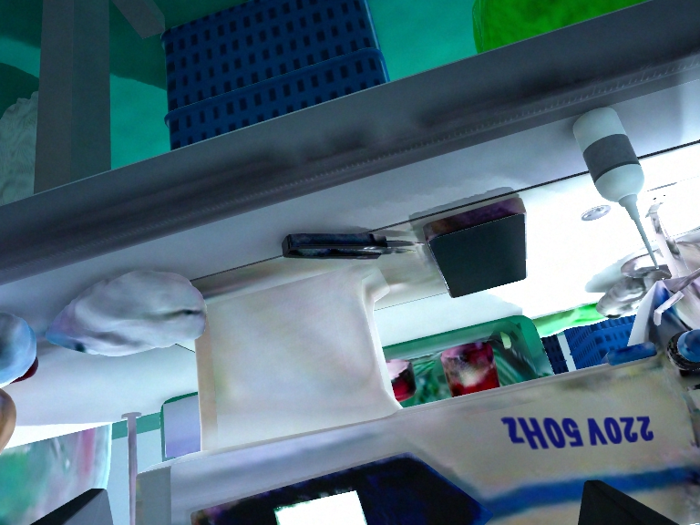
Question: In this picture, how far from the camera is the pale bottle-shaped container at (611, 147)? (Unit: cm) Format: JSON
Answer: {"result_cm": 31}

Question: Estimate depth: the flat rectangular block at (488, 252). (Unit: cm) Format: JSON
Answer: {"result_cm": 46}

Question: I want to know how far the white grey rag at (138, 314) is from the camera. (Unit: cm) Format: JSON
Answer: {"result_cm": 41}

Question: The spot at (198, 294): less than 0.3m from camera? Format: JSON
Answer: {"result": false}

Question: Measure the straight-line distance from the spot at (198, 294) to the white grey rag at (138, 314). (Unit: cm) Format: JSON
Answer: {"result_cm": 4}

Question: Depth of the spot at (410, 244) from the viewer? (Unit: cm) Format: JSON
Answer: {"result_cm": 43}

